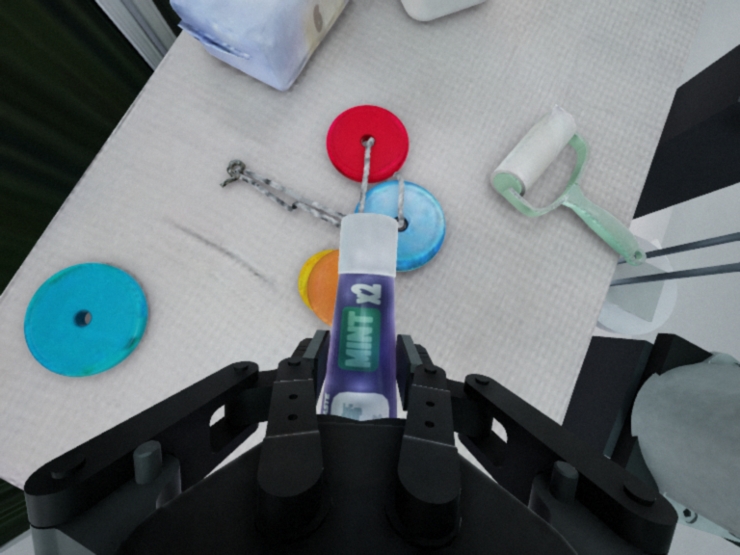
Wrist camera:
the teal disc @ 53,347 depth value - 287mm
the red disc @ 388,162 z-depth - 328mm
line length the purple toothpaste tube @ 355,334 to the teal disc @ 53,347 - 353mm
